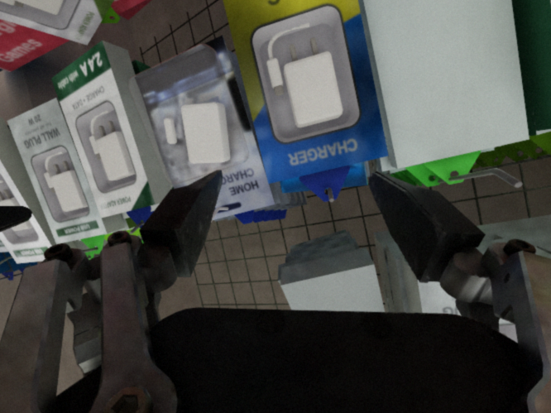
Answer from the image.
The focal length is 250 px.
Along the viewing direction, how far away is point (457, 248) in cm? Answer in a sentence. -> The camera's distance to point (457, 248) comes out to 7.6 centimeters.
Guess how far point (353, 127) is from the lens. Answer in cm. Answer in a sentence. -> Point (353, 127) sits 18.7 centimeters from the camera.
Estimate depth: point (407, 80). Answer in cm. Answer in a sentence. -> Looking through the camera, point (407, 80) is about 19.9 centimeters away.
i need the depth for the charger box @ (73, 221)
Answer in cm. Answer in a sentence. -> The z-distance from the camera to the charger box @ (73, 221) is 30.2 centimeters.
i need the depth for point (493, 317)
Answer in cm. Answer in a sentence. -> The estimated depth of point (493, 317) from the camera is 6.8 centimeters.
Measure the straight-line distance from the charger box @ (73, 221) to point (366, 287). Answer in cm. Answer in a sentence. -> The estimated distance from point (366, 287) to the charger box @ (73, 221) is 34.9 centimeters.
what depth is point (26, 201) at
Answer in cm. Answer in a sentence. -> Along the camera's viewing axis, point (26, 201) is 31.9 centimeters out.
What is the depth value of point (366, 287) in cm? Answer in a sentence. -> Measured from the camera, point (366, 287) is 24.9 centimeters away.
